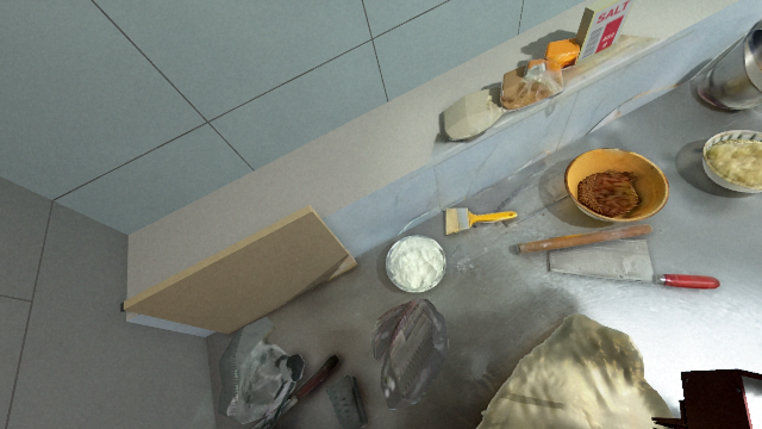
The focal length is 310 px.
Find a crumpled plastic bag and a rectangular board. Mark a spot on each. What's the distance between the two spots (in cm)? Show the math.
Crumpled plastic bag: at (250, 384), depth: about 74.7 cm
Rectangular board: at (214, 288), depth: about 67.7 cm
Difference in the image plane: about 25.3 cm
Depth difference = 74.7 - 67.7 = 7.0 cm
Total distance = sqrt(difference in the image plane^2 + depth difference^2) = sqrt(25.3^2 + 7.0^2) = 26.3 cm
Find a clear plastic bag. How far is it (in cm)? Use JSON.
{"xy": [413, 336], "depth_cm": 66.4}
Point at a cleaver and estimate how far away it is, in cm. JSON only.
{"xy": [629, 266], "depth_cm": 72.3}
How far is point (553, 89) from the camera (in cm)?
69.8
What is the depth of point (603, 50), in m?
0.743
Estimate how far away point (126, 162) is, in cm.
65.7
